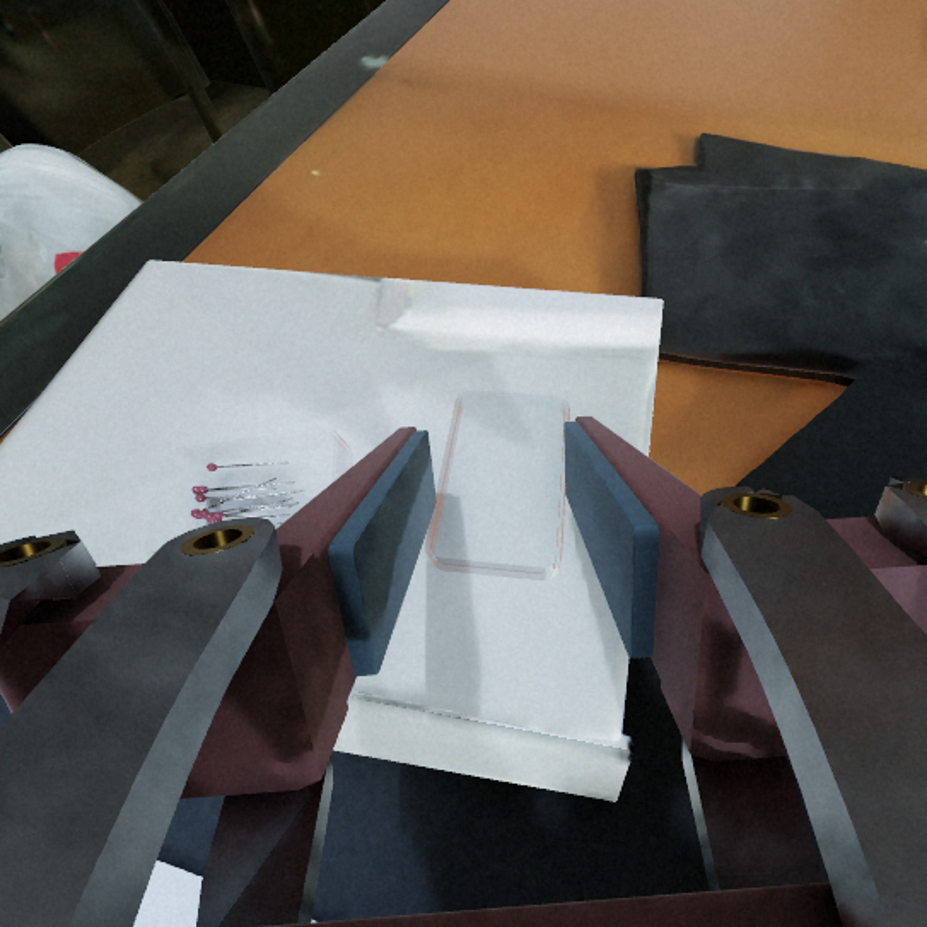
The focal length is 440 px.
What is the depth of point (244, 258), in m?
0.27
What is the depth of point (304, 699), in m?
0.04
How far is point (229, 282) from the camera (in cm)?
17.5
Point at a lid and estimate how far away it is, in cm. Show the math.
Position in the image: (509, 448)
Edge pixels: (438, 478), (564, 489)
Size in the image = √((564 − 438)² + (489 − 478)²) = 126 px
Physical size ≈ 3.2 cm
Distance from the camera = focal length × physical size ÷ size in the image = 440 × 3.2 ÷ 126 = 11.2 cm
